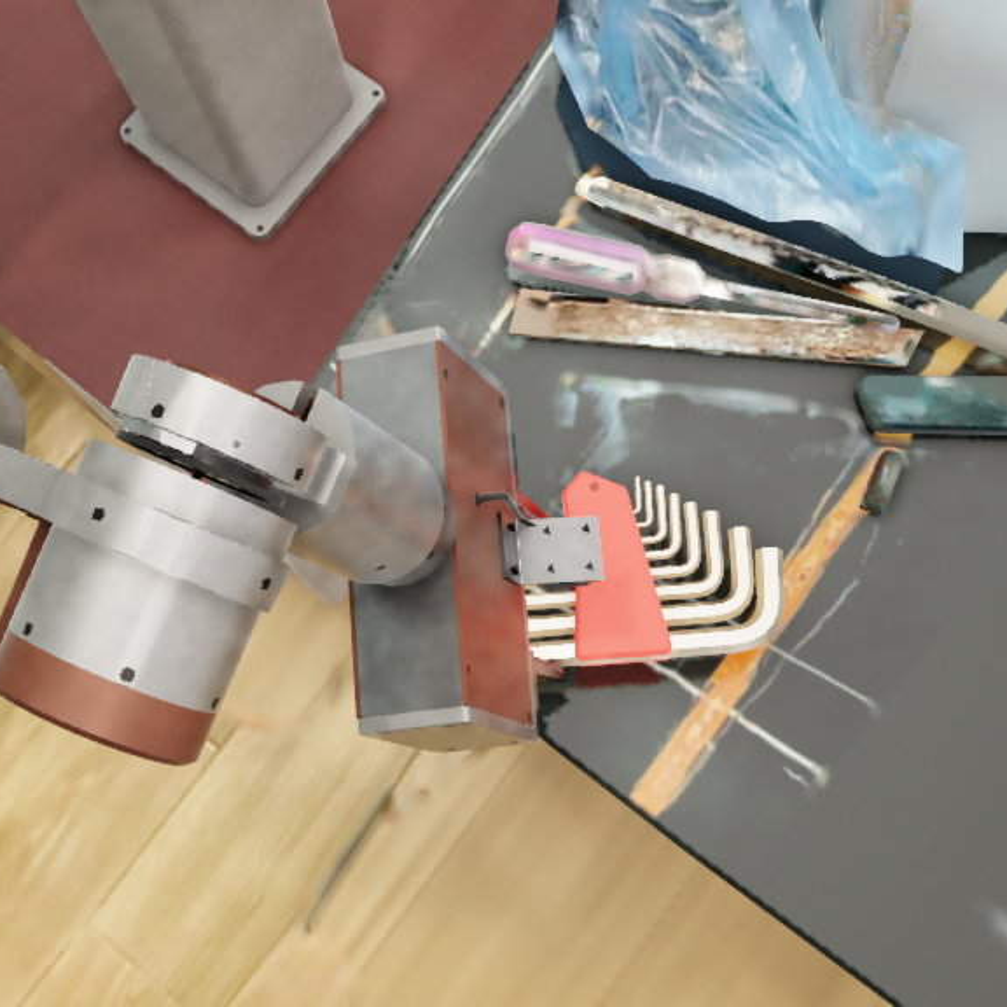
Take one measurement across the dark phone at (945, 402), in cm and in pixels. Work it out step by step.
Real size ≈ 2.9 cm
Endpoints: (945, 433), (946, 376)
Size in the image = √((946 − 945)² + (433 − 376)²) = 57 px
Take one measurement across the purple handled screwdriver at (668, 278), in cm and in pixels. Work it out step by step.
Real size ≈ 19.6 cm
Endpoints: (507, 242), (896, 329)
Size in the image = √((896 − 507)² + (329 − 242)²) = 399 px
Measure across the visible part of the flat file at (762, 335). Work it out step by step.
Real size ≈ 19.8 cm
Endpoints: (514, 311), (912, 351)
Size in the image = √((912 − 514)² + (351 − 311)²) = 400 px
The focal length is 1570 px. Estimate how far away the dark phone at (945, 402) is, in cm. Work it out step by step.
Depth = focal length × real size / size in the image = 1570 × 2.9 / 57 = 79.9 cm
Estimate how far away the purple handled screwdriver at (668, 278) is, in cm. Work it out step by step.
Depth = focal length × real size / size in the image = 1570 × 19.6 / 399 = 77.1 cm
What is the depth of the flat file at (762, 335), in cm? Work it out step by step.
Depth = focal length × real size / size in the image = 1570 × 19.8 / 400 = 77.7 cm
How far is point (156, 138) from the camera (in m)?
1.410
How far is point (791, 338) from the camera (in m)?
0.785
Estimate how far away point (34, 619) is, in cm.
43.4
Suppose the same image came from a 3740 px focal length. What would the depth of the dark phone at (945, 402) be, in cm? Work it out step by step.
Depth = focal length × real size / size in the image = 3740 × 2.9 / 57 = 190.3 cm
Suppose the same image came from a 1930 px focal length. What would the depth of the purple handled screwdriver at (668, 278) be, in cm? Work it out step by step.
Depth = focal length × real size / size in the image = 1930 × 19.6 / 399 = 94.8 cm
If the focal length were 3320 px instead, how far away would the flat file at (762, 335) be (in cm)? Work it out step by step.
Depth = focal length × real size / size in the image = 3320 × 19.8 / 400 = 164.3 cm
